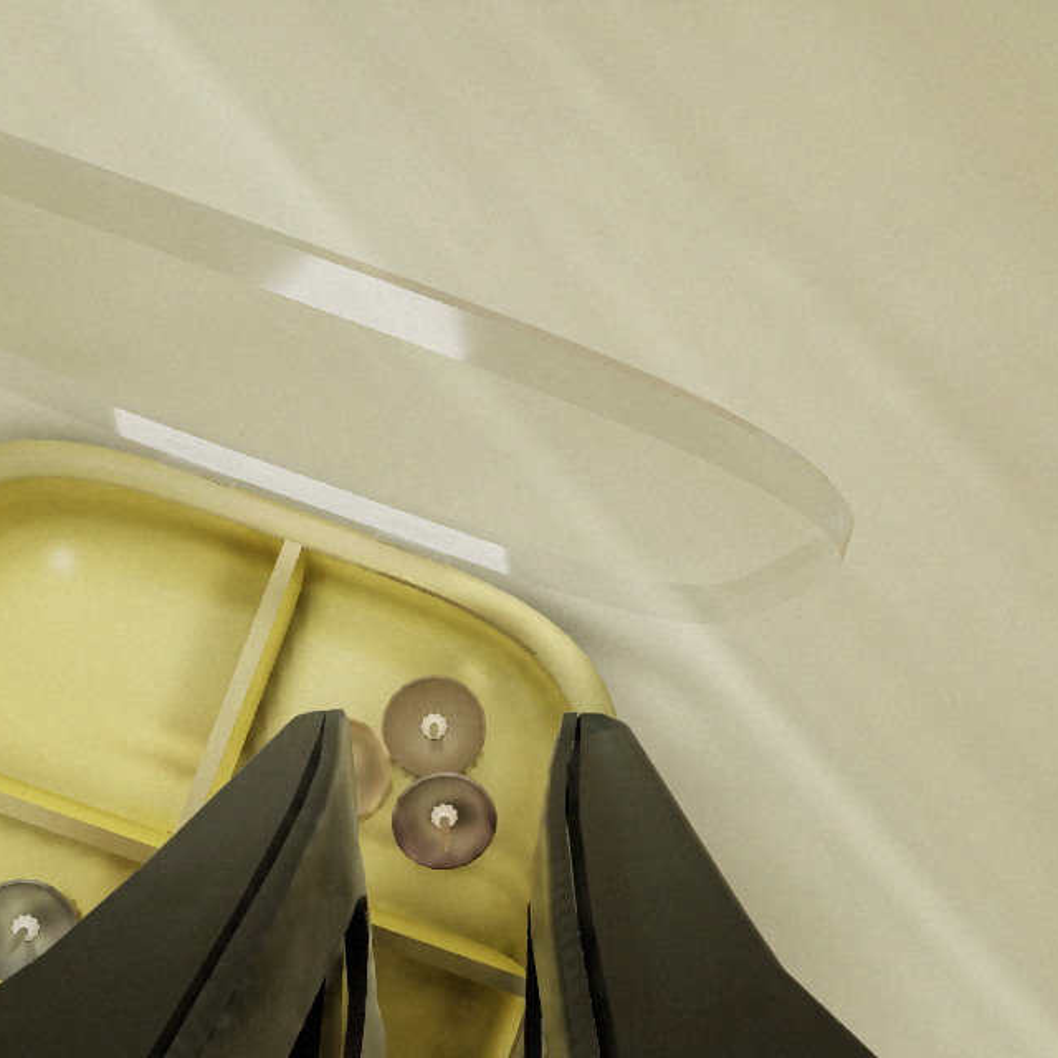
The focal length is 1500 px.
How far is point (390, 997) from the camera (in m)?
0.147
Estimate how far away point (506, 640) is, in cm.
14.2
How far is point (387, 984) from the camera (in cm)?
14.8
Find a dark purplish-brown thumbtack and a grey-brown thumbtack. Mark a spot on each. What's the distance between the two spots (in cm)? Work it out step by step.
Dark purplish-brown thumbtack: at (442, 814), depth ≈ 14.7 cm
Grey-brown thumbtack: at (452, 731), depth ≈ 14.9 cm
Gap in the image plane ≈ 0.8 cm
Depth gap = 14.9 - 14.7 = 0.2 cm
Total distance = sqrt(gap in the image plane^2 + depth gap^2) = sqrt(0.8^2 + 0.2^2) = 0.8 cm
